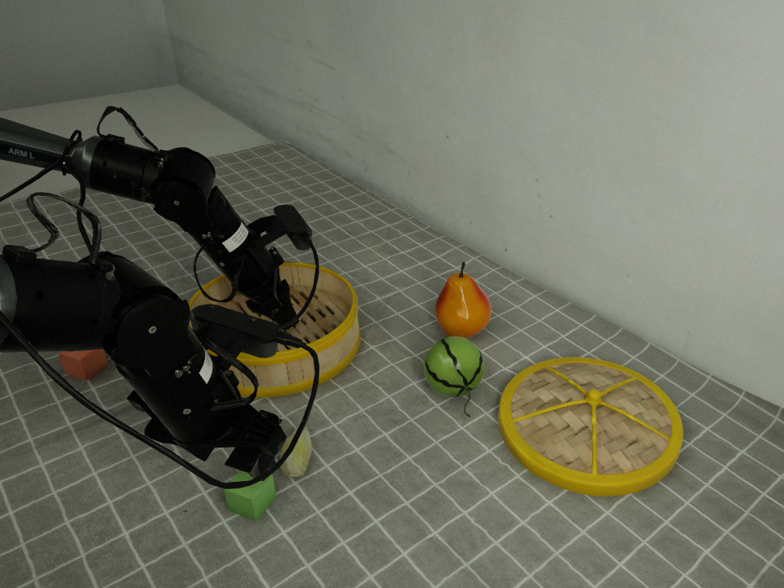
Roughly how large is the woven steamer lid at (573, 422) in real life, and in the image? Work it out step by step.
True span ≈ 21.1 cm
Opposite edges: (499, 404), (680, 449)
Span in pixels = √((680 - 499)² + (449 - 404)²) = 187 px
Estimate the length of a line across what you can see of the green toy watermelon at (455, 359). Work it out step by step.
True span ≈ 7.4 cm
Opposite edges: (444, 396), (463, 337)
Span in pixels = √((463 - 444)² + (396 - 337)²) = 62 px
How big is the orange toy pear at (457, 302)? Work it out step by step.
True span ≈ 8.2 cm
Opposite edges: (445, 283), (477, 333)
Span in pixels = √((477 - 445)² + (333 - 283)²) = 59 px
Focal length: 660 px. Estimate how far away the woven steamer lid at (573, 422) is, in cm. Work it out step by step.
Depth = focal length · true span / span in pixels = 660 · 21.1 / 187 = 74.5 cm
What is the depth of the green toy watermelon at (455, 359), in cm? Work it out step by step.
Depth = focal length · true span / span in pixels = 660 · 7.4 / 62 = 78.8 cm
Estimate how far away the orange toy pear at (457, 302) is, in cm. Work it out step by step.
Depth = focal length · true span / span in pixels = 660 · 8.2 / 59 = 91.7 cm
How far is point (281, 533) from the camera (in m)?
0.648
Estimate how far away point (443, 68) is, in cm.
104.8
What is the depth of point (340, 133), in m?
1.351
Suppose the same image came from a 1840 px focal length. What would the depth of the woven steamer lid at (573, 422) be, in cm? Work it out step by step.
Depth = focal length · true span / span in pixels = 1840 · 21.1 / 187 = 207.6 cm
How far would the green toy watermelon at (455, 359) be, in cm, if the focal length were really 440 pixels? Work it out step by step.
Depth = focal length · true span / span in pixels = 440 · 7.4 / 62 = 52.5 cm
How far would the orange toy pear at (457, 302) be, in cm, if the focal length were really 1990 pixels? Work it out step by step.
Depth = focal length · true span / span in pixels = 1990 · 8.2 / 59 = 276.6 cm
